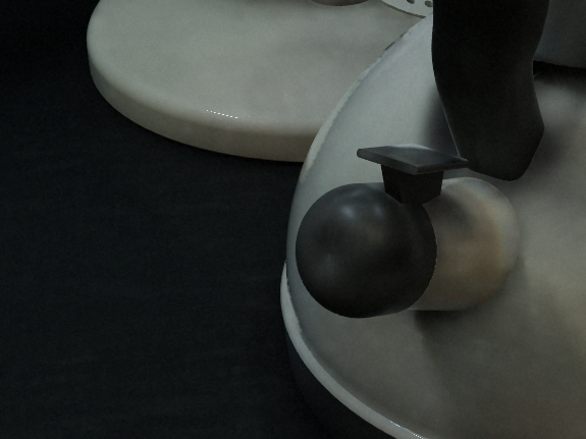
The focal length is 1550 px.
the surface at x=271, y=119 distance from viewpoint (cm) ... 36.6
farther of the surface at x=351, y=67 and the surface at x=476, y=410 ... surface at x=351, y=67
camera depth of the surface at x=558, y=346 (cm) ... 24.2
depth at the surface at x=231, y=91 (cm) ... 37.8
